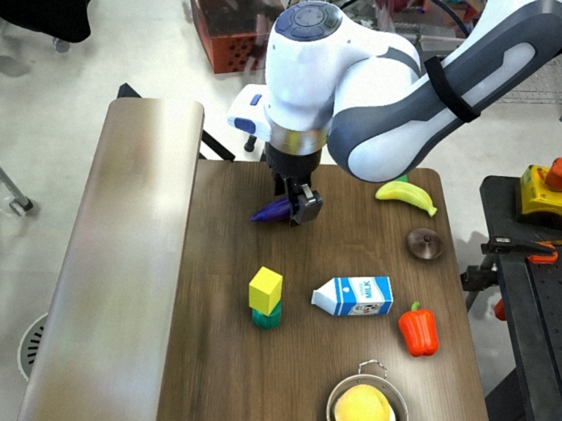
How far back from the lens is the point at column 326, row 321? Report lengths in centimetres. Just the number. 80.6
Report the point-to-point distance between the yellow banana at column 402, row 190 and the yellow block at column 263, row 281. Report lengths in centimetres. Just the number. 31.2
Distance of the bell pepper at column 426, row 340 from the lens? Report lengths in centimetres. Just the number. 75.5
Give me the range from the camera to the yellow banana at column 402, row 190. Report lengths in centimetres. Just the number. 91.8
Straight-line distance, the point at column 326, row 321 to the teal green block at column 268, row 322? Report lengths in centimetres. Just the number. 8.5
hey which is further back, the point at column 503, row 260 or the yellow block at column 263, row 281 point at column 503, row 260
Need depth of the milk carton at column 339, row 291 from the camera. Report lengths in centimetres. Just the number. 78.9
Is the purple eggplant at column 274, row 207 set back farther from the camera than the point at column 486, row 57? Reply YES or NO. YES
